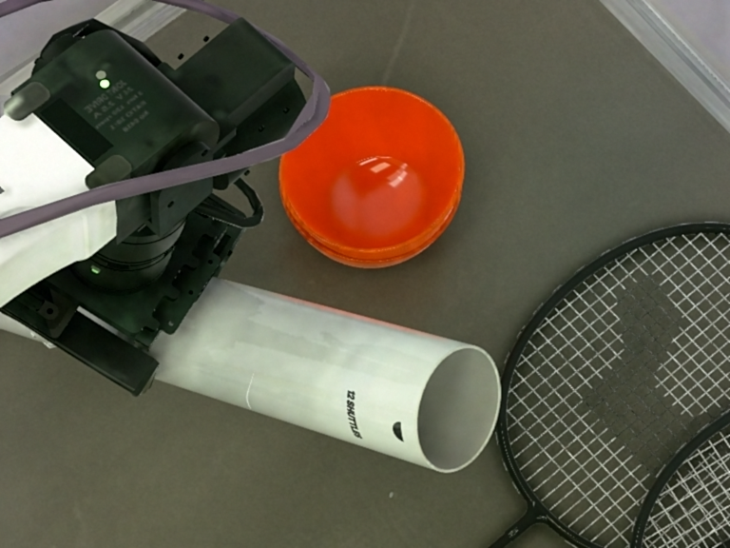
Q: Could you estimate how far the surface at <579, 315> is from the camera?
A: About 1.28 m
Q: what is distance of the surface at <469, 194> to the camera
A: About 1.32 m
Q: How far do you reckon the surface at <469, 194> is from the surface at <579, 315>?
A: About 0.11 m
Q: Give the depth of the surface at <285, 10> relative to the camera.
A: About 1.36 m
